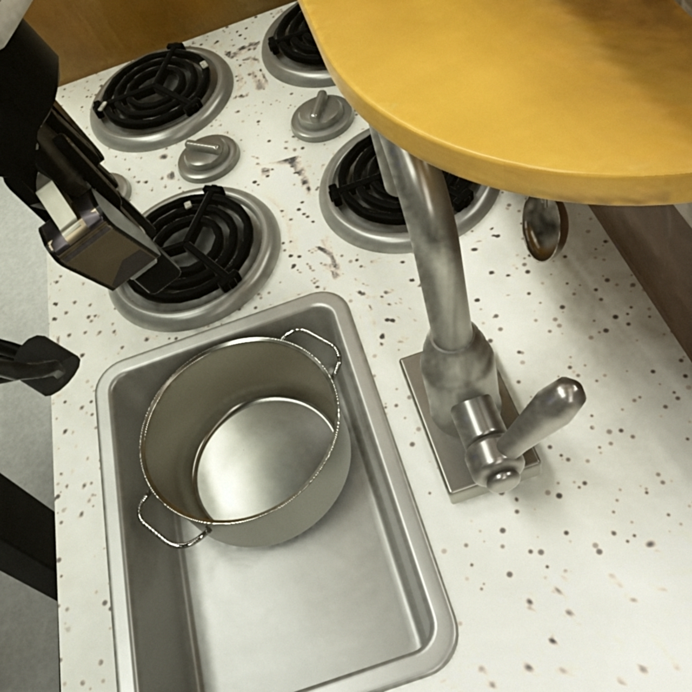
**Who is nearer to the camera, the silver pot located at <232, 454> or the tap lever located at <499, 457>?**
The tap lever

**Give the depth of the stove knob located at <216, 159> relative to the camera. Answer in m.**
0.607 m

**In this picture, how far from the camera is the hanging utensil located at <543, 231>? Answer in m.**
0.423 m

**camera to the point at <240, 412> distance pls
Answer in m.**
0.550 m

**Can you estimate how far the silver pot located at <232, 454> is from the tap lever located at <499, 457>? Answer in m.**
0.227 m

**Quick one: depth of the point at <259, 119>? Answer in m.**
0.639 m

